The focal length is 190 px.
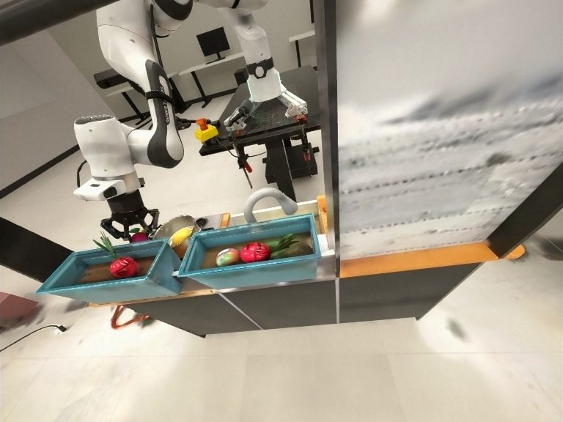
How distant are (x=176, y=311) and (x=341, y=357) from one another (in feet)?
2.262

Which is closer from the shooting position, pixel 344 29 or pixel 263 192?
pixel 344 29

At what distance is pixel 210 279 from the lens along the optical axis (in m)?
0.369

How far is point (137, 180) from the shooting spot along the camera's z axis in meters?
0.505

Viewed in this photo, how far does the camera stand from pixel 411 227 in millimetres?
376

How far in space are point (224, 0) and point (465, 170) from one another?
32.94 inches

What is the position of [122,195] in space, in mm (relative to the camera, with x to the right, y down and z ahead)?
(-418, -41, 485)

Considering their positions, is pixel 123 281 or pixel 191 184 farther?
pixel 191 184

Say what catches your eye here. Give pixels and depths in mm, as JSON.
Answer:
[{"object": "red radish", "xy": [125, 266], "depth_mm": 403}, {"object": "gray faucet", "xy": [289, 209], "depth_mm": 426}, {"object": "red toy vegetable", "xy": [254, 252], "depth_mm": 347}, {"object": "stop button", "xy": [209, 139], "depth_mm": 747}]

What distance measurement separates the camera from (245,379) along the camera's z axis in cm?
79.9

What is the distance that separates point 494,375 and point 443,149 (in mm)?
944

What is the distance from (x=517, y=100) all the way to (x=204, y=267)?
524mm

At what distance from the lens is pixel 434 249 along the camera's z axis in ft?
1.426

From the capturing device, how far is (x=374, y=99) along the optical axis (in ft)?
0.674

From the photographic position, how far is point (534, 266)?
850 mm

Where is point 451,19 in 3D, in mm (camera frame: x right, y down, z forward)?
(149, -168, 162)

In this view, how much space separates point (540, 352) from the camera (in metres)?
0.670

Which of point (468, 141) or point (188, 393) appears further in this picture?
point (188, 393)
